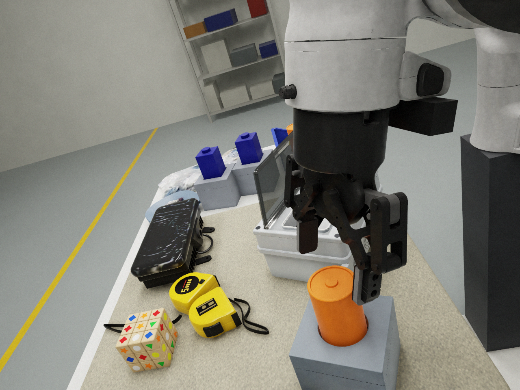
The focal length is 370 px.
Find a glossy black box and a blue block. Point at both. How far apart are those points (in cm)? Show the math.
Glossy black box: at (174, 224), depth ≈ 71.7 cm
Blue block: at (252, 153), depth ≈ 92.6 cm
Offset in the image plane ≈ 21.9 cm
Depth offset = 92.6 - 71.7 = 20.9 cm
Straight-line distance = √(offset in the image plane² + depth offset²) = √(21.9² + 20.9²) = 30.3 cm
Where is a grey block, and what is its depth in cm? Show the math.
Position in the image: (211, 199)
Edges: (196, 191), (237, 184)
Size in pixels = √((237 - 196)² + (191 - 184)²) = 42 px
Real size ≈ 10.6 cm
Distance from the camera = focal length · real size / size in pixels = 370 · 10.6 / 42 = 93.4 cm
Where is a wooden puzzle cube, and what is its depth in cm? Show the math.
Position in the image: (138, 336)
Edges: (115, 347), (178, 334)
Size in pixels = √((178 - 115)² + (347 - 334)²) = 64 px
Real size ≈ 9.0 cm
Distance from the camera = focal length · real size / size in pixels = 370 · 9.0 / 64 = 52.0 cm
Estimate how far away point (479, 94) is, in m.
0.810
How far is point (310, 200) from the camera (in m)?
0.338
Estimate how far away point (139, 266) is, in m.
0.623
